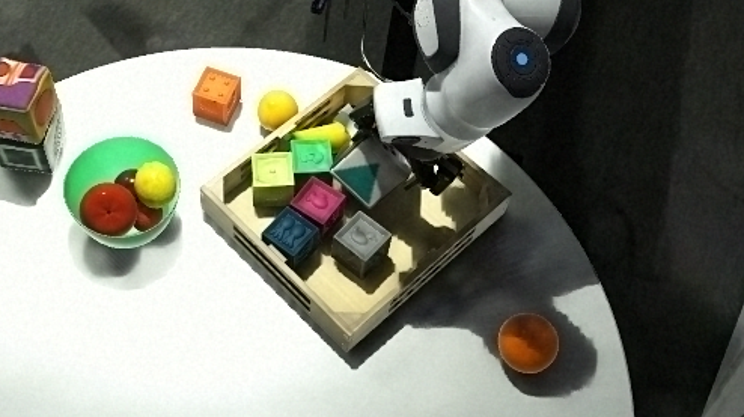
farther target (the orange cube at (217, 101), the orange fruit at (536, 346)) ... The orange cube
